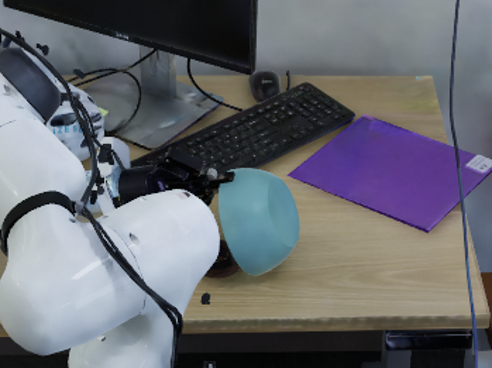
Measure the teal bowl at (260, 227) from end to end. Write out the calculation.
Real span ≈ 15.9 cm
Edge pixels: (246, 167), (272, 269)
Span in the image = sqrt((272 - 246)^2 + (269 - 167)^2) = 105 px
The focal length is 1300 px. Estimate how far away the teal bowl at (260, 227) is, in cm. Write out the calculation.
Distance from the camera = focal length * real span / span in the image = 1300 * 15.9 / 105 = 196.9 cm
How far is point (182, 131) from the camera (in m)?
2.372
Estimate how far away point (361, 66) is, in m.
2.648
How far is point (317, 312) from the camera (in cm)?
196.3
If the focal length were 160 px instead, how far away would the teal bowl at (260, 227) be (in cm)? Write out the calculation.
Distance from the camera = focal length * real span / span in the image = 160 * 15.9 / 105 = 24.2 cm
